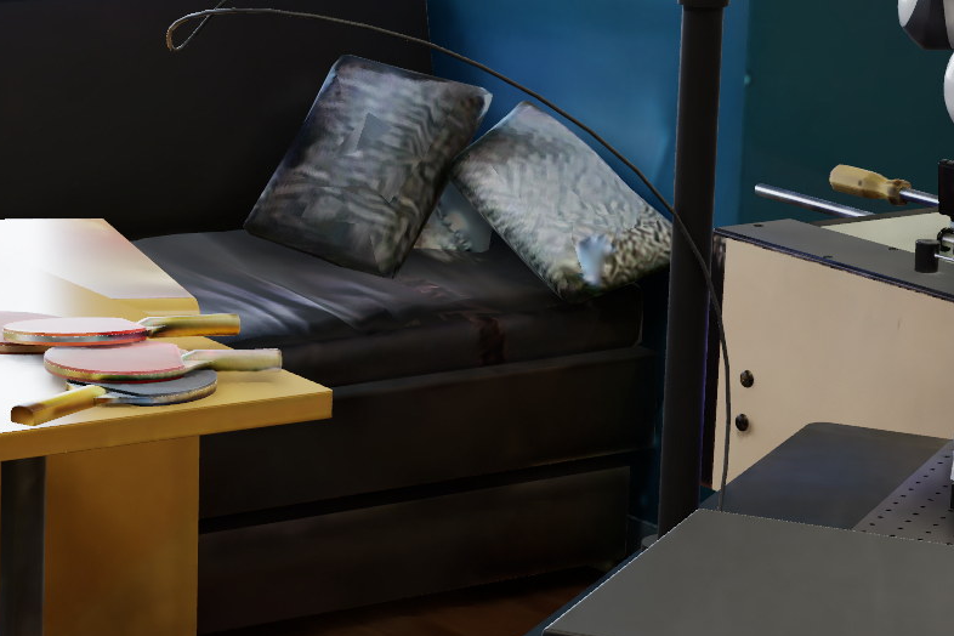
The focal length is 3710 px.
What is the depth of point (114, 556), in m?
4.770
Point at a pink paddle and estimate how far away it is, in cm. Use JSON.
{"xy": [136, 369], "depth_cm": 373.0}
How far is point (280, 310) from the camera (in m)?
5.409
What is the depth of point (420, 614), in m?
5.616
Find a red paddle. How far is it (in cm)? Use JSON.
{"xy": [107, 328], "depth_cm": 384.3}
